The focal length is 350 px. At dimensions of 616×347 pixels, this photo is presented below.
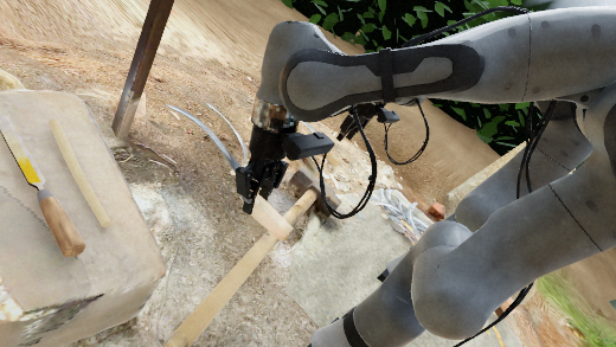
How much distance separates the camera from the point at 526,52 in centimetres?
45.6

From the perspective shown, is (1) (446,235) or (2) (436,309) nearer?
(2) (436,309)

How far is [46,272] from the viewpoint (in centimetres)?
41.2

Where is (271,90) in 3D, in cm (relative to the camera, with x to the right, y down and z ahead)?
(-6.2, -13.8, 59.9)

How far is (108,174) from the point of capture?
1.929 ft

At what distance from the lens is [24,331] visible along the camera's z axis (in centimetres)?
39.0

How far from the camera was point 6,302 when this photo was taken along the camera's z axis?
1.206ft

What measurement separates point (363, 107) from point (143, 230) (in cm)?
88.0

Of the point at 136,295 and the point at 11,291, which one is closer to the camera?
the point at 11,291

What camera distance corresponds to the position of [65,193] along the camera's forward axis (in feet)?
1.679

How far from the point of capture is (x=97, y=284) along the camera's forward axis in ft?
1.455

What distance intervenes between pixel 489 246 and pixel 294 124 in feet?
1.175

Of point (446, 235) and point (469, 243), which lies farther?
point (446, 235)

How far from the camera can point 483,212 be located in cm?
89.8

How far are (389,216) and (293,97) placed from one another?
41.19 inches

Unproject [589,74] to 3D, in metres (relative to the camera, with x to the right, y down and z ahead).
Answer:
(0.321, -0.113, 0.450)

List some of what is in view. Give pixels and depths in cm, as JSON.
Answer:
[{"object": "stake", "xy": [153, 38], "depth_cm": 80.1}, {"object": "sledgehammer", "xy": [178, 341], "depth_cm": 59.9}, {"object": "stick", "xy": [102, 218], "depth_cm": 50.0}]

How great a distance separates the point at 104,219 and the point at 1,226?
0.123m
